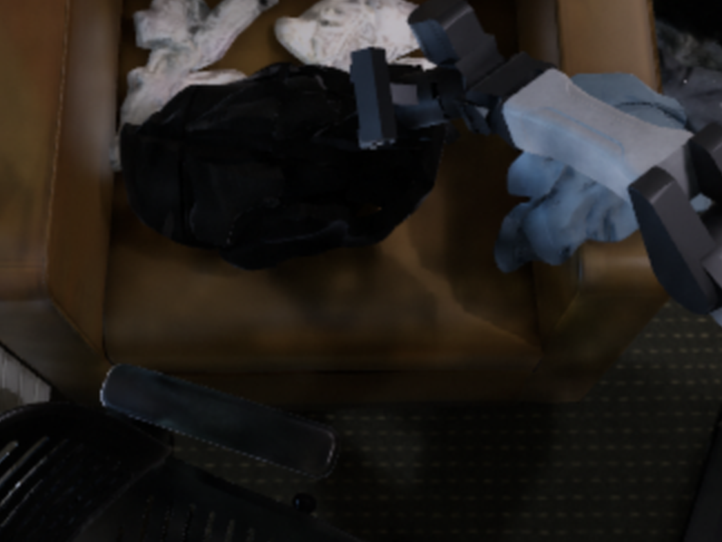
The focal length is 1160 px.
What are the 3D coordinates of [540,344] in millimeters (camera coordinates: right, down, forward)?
(223, 91, 1477)

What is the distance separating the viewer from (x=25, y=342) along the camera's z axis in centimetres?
140.8

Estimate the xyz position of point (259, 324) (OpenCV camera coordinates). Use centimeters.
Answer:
(-12.8, 6.7, 146.5)

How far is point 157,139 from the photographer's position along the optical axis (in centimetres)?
135.4

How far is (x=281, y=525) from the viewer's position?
134.6 centimetres

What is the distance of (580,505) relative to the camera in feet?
5.982

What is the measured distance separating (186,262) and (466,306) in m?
0.359

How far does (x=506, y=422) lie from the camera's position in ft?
6.111

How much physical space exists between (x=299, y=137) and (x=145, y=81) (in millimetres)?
315

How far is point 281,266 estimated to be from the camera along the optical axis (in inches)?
58.16

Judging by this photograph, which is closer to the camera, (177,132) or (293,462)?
(293,462)

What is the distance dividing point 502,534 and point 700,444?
33.9 cm

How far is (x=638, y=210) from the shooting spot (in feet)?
3.030

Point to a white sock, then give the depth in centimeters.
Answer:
(357,25), 154.5 centimeters

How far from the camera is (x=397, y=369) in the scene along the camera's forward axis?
1558 mm

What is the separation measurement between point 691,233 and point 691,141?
7.2cm
